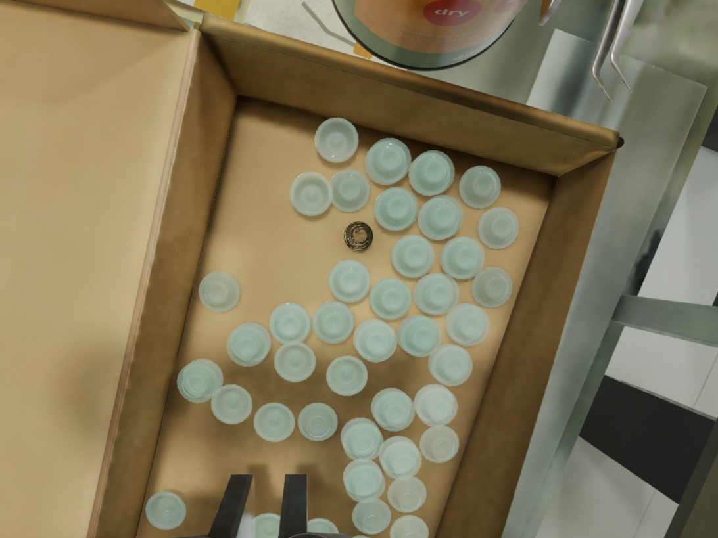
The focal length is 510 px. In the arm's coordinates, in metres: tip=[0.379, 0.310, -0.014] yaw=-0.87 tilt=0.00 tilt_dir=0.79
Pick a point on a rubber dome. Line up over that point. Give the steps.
Rubber dome: at (254, 351)
Spot straight below the gripper: (276, 472)
Error right in the image ≈ -0.006 m
Error up in the image ≈ 0.044 m
Image right, in the arm's axes = (cos(yaw), sin(yaw)) = (cos(-0.87), sin(-0.87)) = (0.645, -0.764)
Image up, in the arm's axes = (-sin(yaw), cos(yaw)) = (0.764, 0.645)
Move = error right · image right + error up · image up = -0.006 · (0.645, -0.764) + 0.044 · (0.764, 0.645) = (0.030, 0.033) m
Goal = tip + move = (0.379, 0.310) + (0.030, 0.033) = (0.409, 0.343) m
Distance to move = √(0.030² + 0.033²) = 0.045 m
Lined up to begin with (within 0.02 m)? 0.045 ≥ 0.02, so no
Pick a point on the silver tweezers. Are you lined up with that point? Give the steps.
Silver tweezers: at (629, 10)
Spot straight below the gripper: (276, 472)
Error right in the image ≈ 0.105 m
Error up in the image ≈ 0.148 m
Image right, in the arm's axes = (cos(yaw), sin(yaw)) = (cos(-0.87), sin(-0.87)) = (0.645, -0.764)
Image up, in the arm's axes = (-sin(yaw), cos(yaw)) = (0.764, 0.645)
Move = error right · image right + error up · image up = 0.105 · (0.645, -0.764) + 0.148 · (0.764, 0.645) = (0.181, 0.015) m
Goal = tip + move = (0.379, 0.310) + (0.181, 0.015) = (0.560, 0.325) m
Distance to move = √(0.181² + 0.015²) = 0.182 m
Lined up (within 0.02 m)? 0.182 ≥ 0.02, so no
